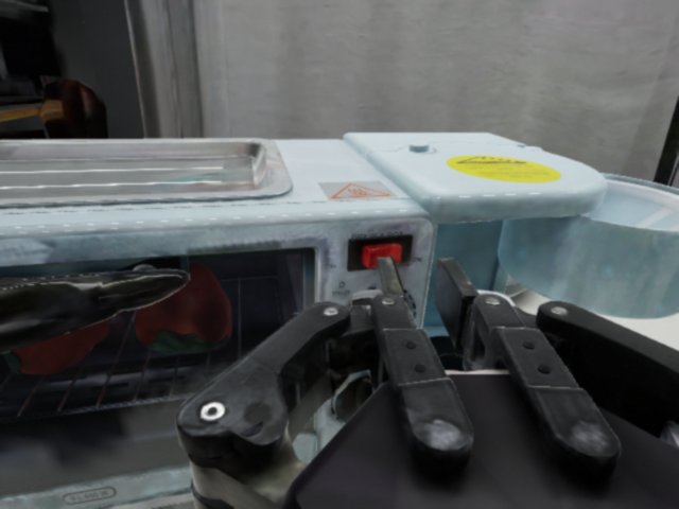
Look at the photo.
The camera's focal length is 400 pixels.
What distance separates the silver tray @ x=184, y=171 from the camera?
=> around 261 millimeters
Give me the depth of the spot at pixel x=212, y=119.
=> around 1078 millimeters
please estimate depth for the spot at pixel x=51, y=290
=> around 135 millimeters
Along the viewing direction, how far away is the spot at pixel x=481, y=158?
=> around 257 millimeters
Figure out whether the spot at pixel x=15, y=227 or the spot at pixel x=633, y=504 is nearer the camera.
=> the spot at pixel x=633, y=504
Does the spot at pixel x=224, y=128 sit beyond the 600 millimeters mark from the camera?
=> yes
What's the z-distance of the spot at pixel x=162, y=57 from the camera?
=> around 1025 millimeters
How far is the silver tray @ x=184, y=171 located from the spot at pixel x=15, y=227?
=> around 123 millimeters
